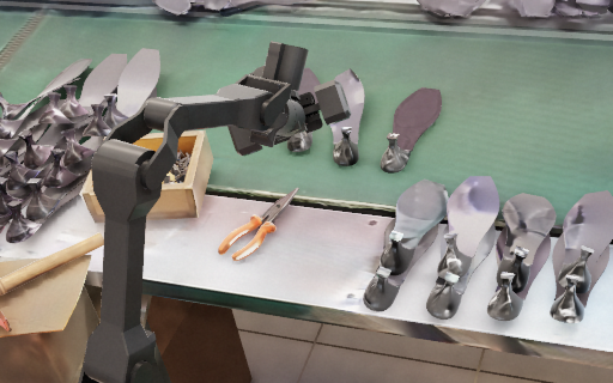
<question>Does the grey heeled sole near (449, 292) or the surface at (85, 214) sit farther from the camera?</question>
<answer>the surface at (85, 214)</answer>
<question>What's the range from the camera to the surface at (314, 64)?</question>
<answer>6 ft</answer>
<question>Estimate the true distance between the surface at (314, 291) and the surface at (314, 64).</question>
<answer>2 ft</answer>
<question>Judging by depth only, is the surface at (60, 341) nearer to the viewer than the surface at (368, 134)?</question>
<answer>yes</answer>
<question>The surface at (467, 223) — depth?</question>
<answer>5 ft</answer>
<question>depth of the surface at (314, 291)</question>
<answer>5 ft</answer>
